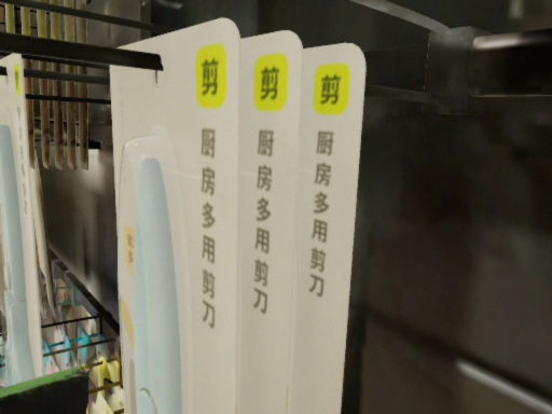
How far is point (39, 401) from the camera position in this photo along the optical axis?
0.168m

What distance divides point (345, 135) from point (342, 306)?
5.8 cm

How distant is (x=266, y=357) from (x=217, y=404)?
21 mm

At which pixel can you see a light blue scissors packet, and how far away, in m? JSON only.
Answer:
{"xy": [174, 220], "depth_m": 0.142}

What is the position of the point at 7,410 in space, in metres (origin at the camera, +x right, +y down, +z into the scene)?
(-0.097, 0.073, 0.161)

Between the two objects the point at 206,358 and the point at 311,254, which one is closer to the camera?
the point at 206,358

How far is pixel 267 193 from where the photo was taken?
5.41 inches

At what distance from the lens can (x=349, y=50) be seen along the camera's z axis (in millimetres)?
139

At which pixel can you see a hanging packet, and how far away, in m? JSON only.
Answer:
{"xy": [40, 205], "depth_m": 0.726}

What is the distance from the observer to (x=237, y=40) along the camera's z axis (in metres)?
0.108

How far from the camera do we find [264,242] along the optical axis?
141mm

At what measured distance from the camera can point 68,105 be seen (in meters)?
0.626

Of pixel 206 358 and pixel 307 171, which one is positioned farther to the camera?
pixel 307 171

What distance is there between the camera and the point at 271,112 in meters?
0.132

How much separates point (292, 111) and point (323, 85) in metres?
0.031

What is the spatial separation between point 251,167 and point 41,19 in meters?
0.576

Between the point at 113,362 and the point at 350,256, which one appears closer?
the point at 350,256

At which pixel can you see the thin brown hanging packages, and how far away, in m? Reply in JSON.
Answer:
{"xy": [58, 134], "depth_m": 0.618}

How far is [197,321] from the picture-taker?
141 millimetres

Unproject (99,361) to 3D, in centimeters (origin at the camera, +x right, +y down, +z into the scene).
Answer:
(-29.5, 25.9, 74.5)
